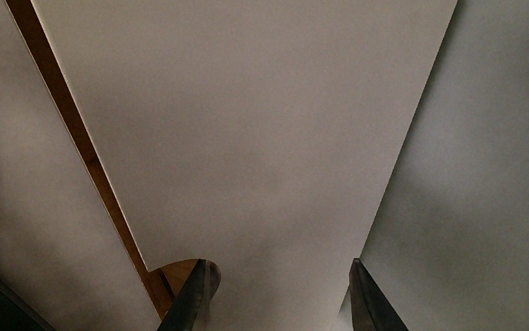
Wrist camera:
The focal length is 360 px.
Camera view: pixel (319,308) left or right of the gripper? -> right
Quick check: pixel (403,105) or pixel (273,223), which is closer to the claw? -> pixel (273,223)
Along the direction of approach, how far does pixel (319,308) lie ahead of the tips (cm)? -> ~2.8 cm
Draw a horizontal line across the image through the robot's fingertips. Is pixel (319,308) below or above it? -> below
